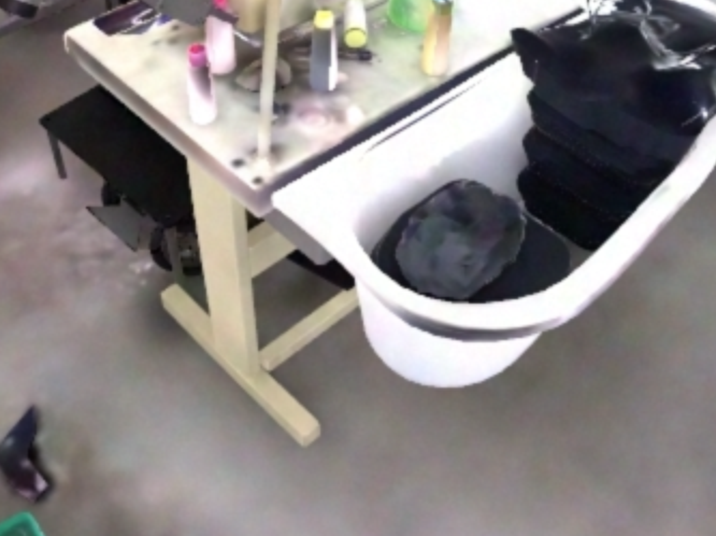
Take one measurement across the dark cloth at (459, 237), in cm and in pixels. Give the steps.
Physical span ≈ 13.6 cm
Edges: (431, 200), (492, 280)
Apparent span = √((492 - 431)² + (280 - 200)²) = 101 px
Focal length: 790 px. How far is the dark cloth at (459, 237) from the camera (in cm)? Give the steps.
Depth = focal length · physical span / apparent span = 790 · 13.6 / 101 = 106.4 cm
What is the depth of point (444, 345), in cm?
97.0
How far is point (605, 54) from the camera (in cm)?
114.6
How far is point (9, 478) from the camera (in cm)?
142.2
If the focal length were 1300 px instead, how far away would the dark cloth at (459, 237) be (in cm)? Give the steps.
Depth = focal length · physical span / apparent span = 1300 · 13.6 / 101 = 175.0 cm
